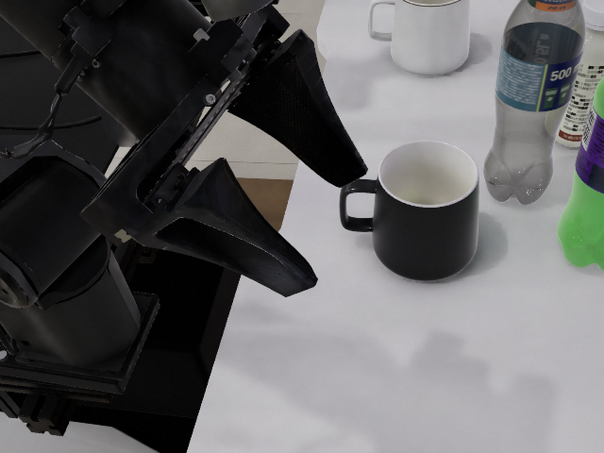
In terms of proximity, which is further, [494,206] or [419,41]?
[419,41]

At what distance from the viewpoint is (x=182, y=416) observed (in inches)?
42.07

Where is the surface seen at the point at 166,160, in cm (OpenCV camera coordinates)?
(-5.4, -2.6, 25.8)

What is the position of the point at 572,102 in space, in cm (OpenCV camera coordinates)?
(26.0, -11.9, 63.2)

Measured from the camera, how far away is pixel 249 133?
187.1cm

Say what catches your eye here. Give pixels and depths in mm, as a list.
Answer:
- white cup [419,34]: 744 mm
- black cup [415,242]: 536 mm

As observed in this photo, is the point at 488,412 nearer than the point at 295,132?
No

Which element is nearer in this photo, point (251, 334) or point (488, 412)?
point (488, 412)

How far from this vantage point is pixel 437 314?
54.7 cm

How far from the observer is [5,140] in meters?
0.42

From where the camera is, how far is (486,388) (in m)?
0.50

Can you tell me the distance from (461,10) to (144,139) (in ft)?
1.88

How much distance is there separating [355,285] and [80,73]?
37.2 cm

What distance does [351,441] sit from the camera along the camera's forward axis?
0.48m

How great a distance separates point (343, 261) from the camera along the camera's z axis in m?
0.60

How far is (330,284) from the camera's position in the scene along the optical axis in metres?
0.58

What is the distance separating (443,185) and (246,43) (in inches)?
14.80

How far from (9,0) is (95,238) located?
0.767 ft
